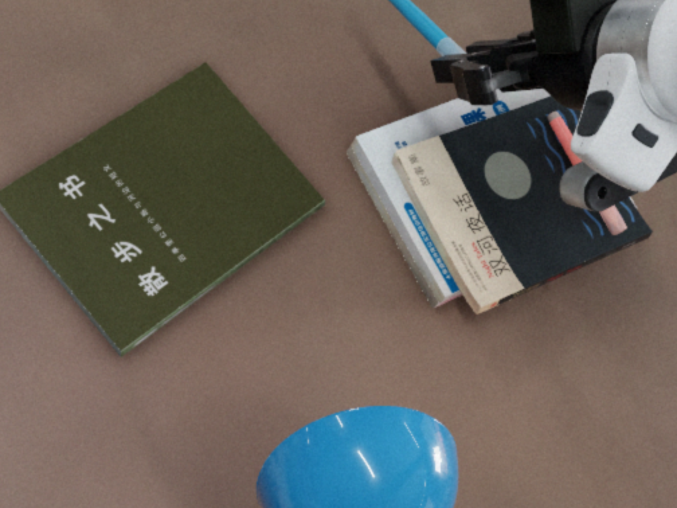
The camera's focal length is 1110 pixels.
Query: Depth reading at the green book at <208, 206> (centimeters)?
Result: Looks like 98.3 cm.
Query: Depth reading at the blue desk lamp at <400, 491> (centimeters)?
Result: Looks like 57.7 cm.
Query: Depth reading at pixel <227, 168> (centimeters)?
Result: Looks like 100.3 cm.
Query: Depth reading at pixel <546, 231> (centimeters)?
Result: Looks like 103.9 cm.
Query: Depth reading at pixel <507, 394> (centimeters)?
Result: Looks like 101.9 cm.
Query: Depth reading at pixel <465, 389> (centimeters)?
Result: Looks like 100.8 cm.
